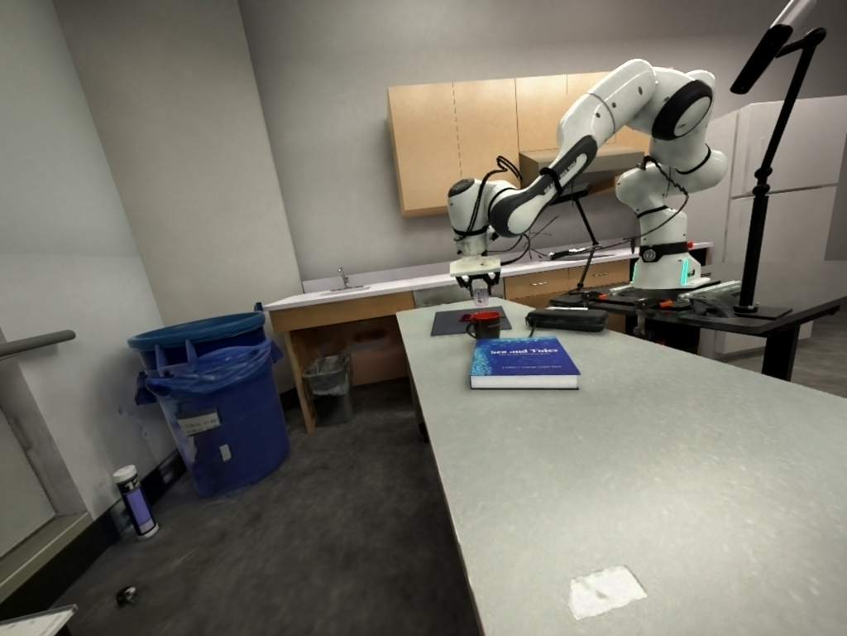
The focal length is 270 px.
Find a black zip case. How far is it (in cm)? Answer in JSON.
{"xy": [551, 320], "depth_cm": 87.9}
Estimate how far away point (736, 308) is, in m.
0.665
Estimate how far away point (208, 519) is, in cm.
125.2
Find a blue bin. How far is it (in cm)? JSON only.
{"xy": [210, 365], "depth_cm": 123.7}
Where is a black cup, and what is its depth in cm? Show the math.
Location: (483, 330)
Edges: (466, 325), (500, 325)
Size in pixels = 500 - 466 = 34 px
Actual size ≈ 10.2 cm
Distance from the camera = focal length * actual size / size in pixels = 270 * 10.2 / 34 = 81.0 cm
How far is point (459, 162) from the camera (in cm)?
190.0
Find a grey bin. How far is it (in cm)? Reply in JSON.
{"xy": [332, 376], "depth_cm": 177.1}
